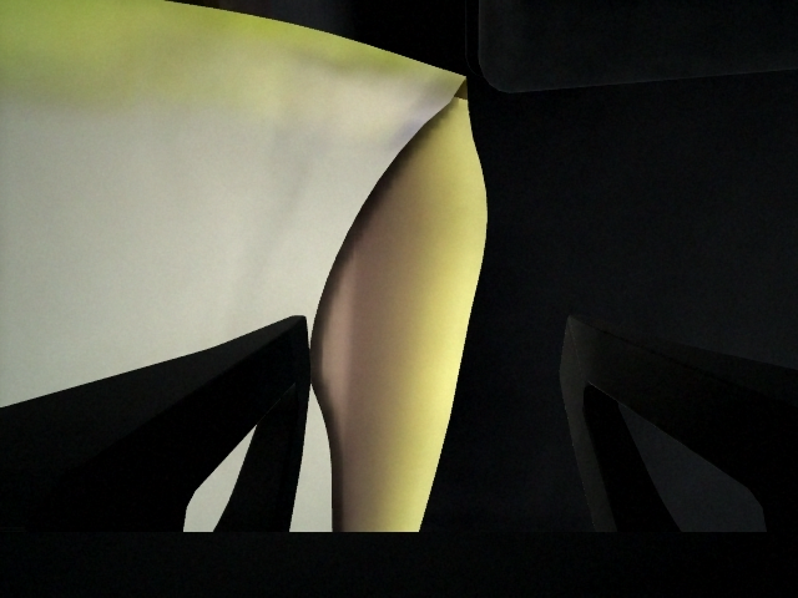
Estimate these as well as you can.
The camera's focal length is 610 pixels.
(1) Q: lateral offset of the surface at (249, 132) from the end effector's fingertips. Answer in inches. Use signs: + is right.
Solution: -1.5
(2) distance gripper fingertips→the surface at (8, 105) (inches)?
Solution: 3.8
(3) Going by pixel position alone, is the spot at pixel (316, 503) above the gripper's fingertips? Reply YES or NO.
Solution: NO.
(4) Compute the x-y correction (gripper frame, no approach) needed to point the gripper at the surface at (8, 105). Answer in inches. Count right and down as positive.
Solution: (-3.3, -1.6)
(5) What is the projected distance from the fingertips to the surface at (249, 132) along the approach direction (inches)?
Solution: 1.1
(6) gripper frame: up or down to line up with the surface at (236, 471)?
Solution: down
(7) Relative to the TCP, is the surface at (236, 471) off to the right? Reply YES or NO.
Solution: NO.
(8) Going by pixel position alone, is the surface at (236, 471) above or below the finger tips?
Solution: Below.
